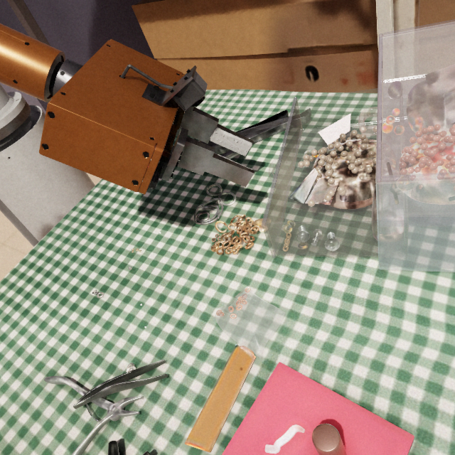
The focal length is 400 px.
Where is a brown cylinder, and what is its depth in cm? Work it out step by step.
Pixel: (320, 440)
Edges: (312, 439), (341, 439)
Size in pixels = 341 − 312 = 29 px
Real size ≈ 1.5 cm
Depth = focal length × real size / size in pixels = 400 × 1.5 / 29 = 20.7 cm
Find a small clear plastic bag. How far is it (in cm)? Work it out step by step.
Pixel: (260, 317)
Edges: (234, 340), (263, 300)
Size in pixels = √((263 − 234)² + (340 − 300)²) = 49 px
Real size ≈ 4.0 cm
Depth = focal length × real size / size in pixels = 400 × 4.0 / 49 = 32.7 cm
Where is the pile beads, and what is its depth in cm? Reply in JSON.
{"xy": [335, 176], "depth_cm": 36.6}
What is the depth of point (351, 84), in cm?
94.1
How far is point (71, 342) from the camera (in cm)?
35.6
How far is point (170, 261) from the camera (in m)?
0.39
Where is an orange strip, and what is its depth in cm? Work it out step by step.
Pixel: (208, 423)
Edges: (197, 448), (247, 348)
Size in pixels = √((247 − 197)² + (448 − 348)²) = 112 px
Real size ≈ 7.4 cm
Depth = focal length × real size / size in pixels = 400 × 7.4 / 112 = 26.4 cm
